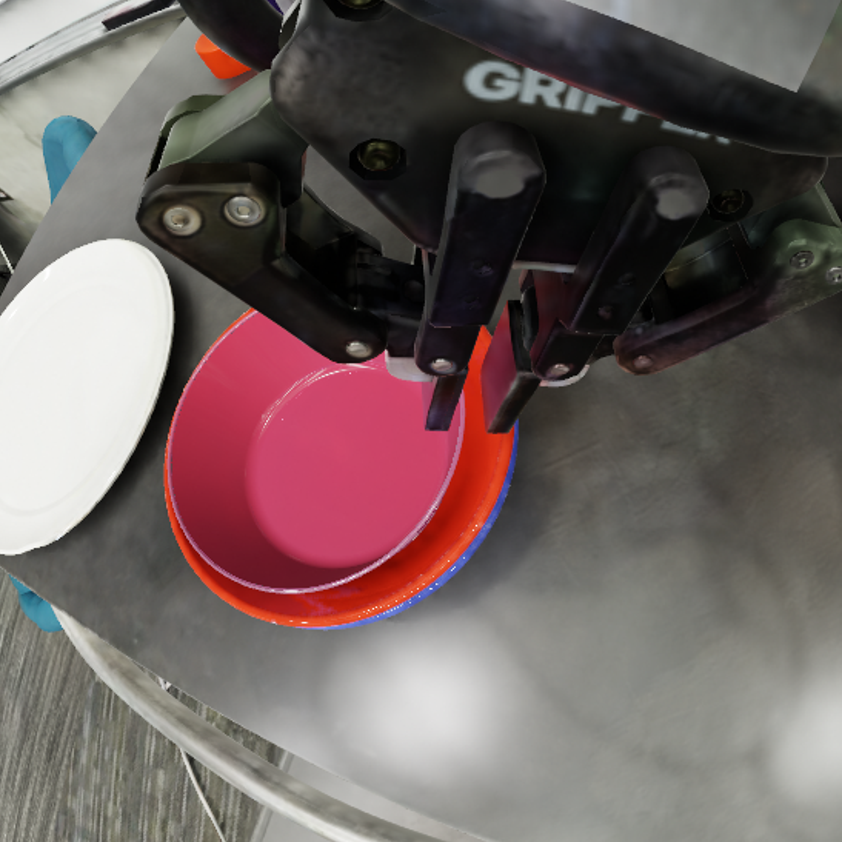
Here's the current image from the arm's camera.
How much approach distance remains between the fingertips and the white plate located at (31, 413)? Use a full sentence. Along where the gripper points, the separation between its tips and the white plate located at (31, 413) is 17.6 centimetres.
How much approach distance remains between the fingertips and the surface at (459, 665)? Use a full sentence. Along where the gripper points, the separation between its tips and the surface at (459, 665) is 7.9 centimetres.
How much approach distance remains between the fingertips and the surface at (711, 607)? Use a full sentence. Along where the gripper points, the separation between its tips and the surface at (711, 607) is 4.1 centimetres.
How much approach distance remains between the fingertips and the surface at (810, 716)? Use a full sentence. Along where the gripper points, the separation between its tips and the surface at (810, 716) is 2.8 centimetres.
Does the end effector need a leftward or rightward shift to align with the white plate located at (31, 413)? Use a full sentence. To reach the white plate located at (31, 413), the hand has to go left.
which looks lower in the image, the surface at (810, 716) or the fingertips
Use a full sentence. In the image, the surface at (810, 716) appears lower than the fingertips.
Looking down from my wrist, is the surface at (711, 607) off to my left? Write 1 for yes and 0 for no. 0
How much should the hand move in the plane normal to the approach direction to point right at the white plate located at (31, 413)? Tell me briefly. Go 25.4 centimetres to the left and 8.1 centimetres up.
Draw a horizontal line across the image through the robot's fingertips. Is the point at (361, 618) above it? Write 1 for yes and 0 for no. 0.
